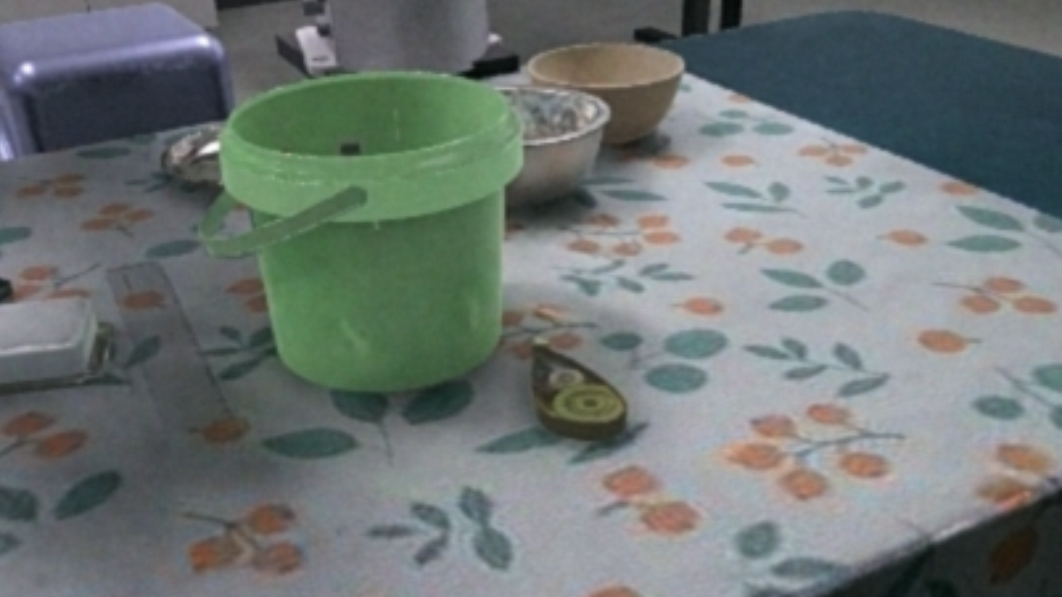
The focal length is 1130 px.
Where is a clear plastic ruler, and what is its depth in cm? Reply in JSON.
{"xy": [151, 323], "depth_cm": 62.2}
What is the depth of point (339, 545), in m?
0.454
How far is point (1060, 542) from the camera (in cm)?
48.8
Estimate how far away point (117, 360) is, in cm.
59.2
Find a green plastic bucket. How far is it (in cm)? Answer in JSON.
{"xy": [400, 257], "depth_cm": 51.6}
